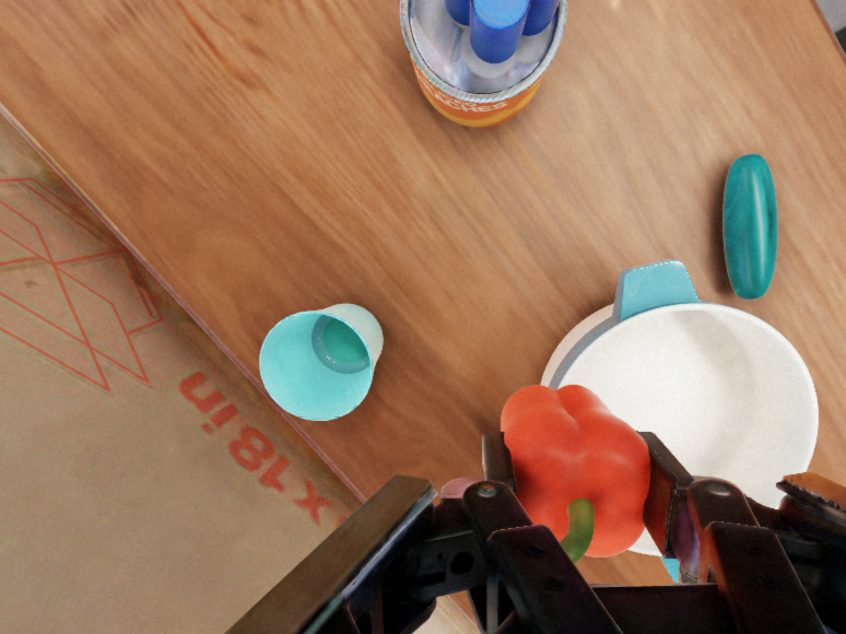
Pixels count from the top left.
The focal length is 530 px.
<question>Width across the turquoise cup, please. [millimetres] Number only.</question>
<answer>59</answer>
